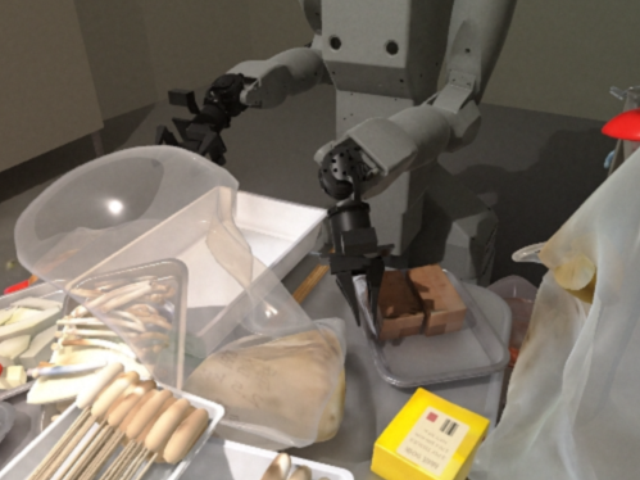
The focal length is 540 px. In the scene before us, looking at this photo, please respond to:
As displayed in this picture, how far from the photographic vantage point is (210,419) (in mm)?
579

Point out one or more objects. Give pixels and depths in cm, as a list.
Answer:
- brown rectangular block [400,282]: 83.7 cm
- yellow tissue pack [426,440]: 58.7 cm

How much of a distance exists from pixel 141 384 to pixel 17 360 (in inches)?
11.15

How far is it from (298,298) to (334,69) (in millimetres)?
503

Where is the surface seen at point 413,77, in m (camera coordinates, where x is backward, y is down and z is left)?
(-1.056, -0.320, -0.185)

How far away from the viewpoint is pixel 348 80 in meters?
1.119

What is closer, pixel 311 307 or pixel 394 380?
pixel 394 380

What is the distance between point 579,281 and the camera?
0.480 m

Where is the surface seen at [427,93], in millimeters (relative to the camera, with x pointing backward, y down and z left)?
(-1159, -318, -233)

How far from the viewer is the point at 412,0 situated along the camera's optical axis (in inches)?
37.64

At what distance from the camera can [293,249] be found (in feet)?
2.990

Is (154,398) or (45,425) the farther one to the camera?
(45,425)

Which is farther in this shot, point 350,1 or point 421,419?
point 350,1

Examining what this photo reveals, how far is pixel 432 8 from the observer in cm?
106.2

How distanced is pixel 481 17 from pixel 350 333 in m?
0.625

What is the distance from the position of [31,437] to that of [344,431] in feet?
1.266

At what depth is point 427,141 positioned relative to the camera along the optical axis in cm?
90.5

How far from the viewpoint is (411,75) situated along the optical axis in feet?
3.411
